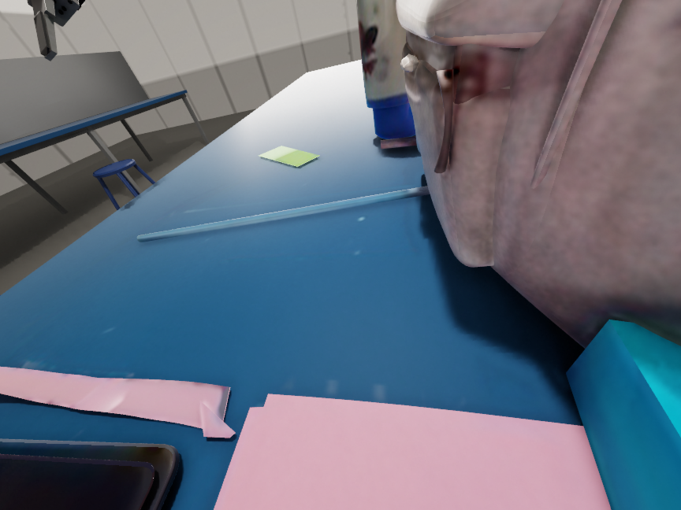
The picture puts the light blue glue stick @ (x=405, y=192) at a depth of 203mm.
The surface at (x=632, y=261) appears at a camera distance of 67mm.
The distance between the lens and the pink paper strip @ (x=182, y=404) is 106mm.
The picture puts the surface at (x=634, y=380) at a depth of 59mm.
Along the camera's viewing axis, the surface at (x=560, y=323) is 89mm out.
The distance from the light blue glue stick @ (x=405, y=192) to the pink paper strip @ (x=182, y=404) is 199mm.
Relative to the camera, the surface at (x=526, y=452) sits at a depth of 73mm.
The estimated depth of the surface at (x=644, y=163) from the camera is 64mm.
